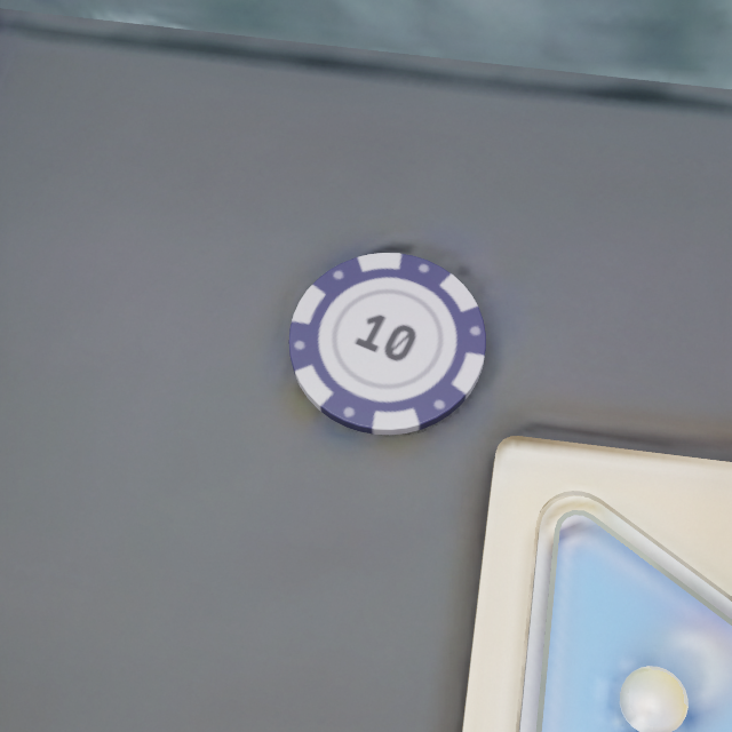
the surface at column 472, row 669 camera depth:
0.203 m
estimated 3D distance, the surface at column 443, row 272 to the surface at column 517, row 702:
0.088 m
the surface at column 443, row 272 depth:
0.239 m
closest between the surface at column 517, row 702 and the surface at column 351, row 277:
the surface at column 517, row 702
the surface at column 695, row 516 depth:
0.214 m
